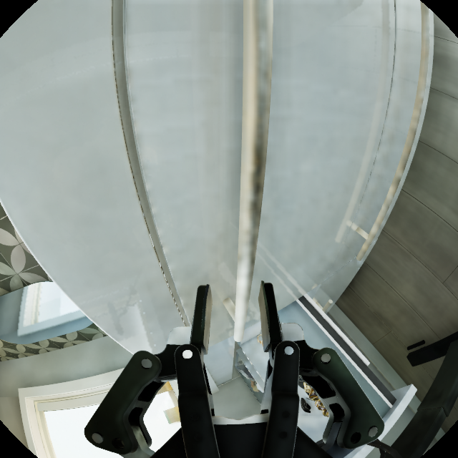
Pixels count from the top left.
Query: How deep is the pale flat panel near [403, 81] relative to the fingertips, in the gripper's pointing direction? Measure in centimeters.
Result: 14.6 cm along the approach axis.
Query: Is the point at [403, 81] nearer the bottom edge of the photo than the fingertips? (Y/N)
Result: N.
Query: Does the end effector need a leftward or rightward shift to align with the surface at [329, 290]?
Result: Right, as far as I can tell.
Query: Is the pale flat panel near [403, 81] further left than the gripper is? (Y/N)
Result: N
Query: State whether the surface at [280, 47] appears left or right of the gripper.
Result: Right for the surface at [280, 47].
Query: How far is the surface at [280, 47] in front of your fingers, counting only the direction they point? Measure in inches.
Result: Approximately 1.9 in.
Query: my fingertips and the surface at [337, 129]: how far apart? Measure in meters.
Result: Estimated at 0.139 m.
